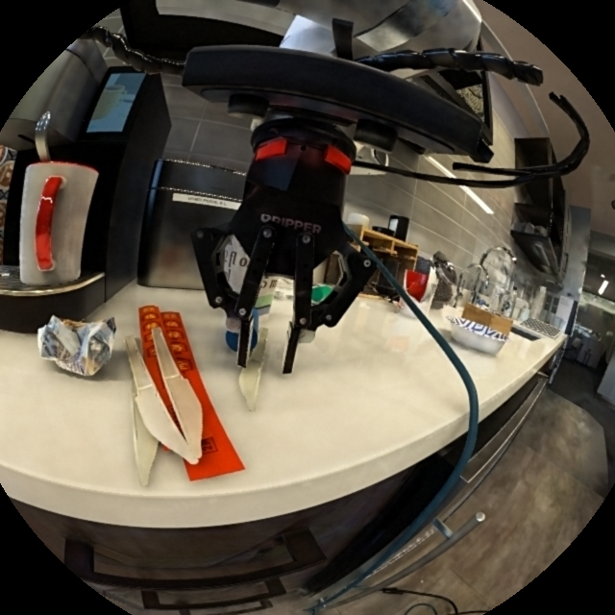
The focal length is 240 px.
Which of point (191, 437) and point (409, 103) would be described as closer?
point (409, 103)

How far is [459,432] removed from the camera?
18.7 cm

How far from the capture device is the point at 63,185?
11.6 cm

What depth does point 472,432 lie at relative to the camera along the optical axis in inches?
6.14

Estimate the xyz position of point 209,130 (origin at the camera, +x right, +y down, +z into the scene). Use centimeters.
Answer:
(-26.0, -47.3, 49.4)

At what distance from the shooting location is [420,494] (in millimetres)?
192

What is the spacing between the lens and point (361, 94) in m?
0.068

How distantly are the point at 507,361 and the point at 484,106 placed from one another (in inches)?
32.85

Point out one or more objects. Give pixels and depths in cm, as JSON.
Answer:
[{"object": "dark blue tube", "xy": [467, 381], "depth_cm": 17.9}, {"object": "plastic knife", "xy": [251, 381], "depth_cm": 17.1}, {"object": "crumpled snack wrapper", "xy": [86, 359], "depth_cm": 10.5}]

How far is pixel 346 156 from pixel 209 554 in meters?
0.331

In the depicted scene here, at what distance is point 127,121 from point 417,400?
44.6cm

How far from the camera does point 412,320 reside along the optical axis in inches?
20.48

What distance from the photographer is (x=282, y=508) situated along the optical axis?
0.333 ft

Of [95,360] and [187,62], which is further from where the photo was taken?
[95,360]

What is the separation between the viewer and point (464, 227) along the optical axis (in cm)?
104.0

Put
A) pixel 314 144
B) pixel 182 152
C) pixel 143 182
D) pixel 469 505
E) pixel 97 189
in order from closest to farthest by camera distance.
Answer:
pixel 314 144 → pixel 97 189 → pixel 143 182 → pixel 182 152 → pixel 469 505

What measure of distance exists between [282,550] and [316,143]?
1.148 feet

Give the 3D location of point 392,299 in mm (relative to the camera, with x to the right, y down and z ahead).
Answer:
(250, -24, 689)
